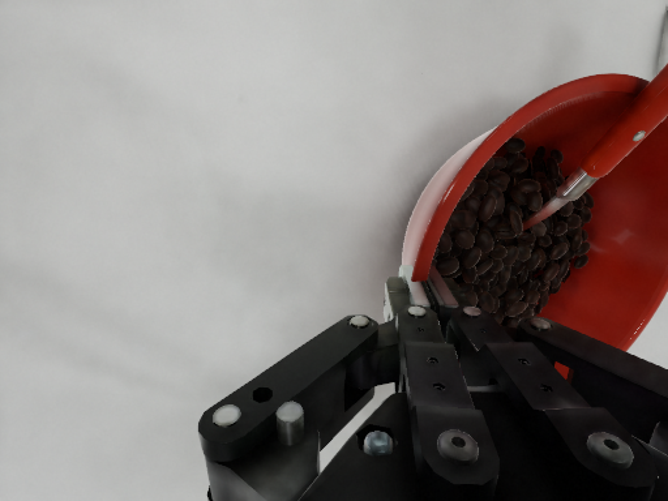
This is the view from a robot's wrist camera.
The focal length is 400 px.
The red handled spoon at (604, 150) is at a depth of one hundred sixty-three millimetres.
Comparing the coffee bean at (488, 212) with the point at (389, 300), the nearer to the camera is the point at (389, 300).
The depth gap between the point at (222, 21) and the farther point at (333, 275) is fifty-five millimetres.
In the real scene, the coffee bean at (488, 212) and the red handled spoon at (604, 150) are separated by fifty millimetres, point to point.
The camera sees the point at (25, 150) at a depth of one hundred thirty-eight millimetres.
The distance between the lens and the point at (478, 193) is one hundred ninety-two millimetres.
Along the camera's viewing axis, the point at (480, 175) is one hundred ninety-two millimetres out.
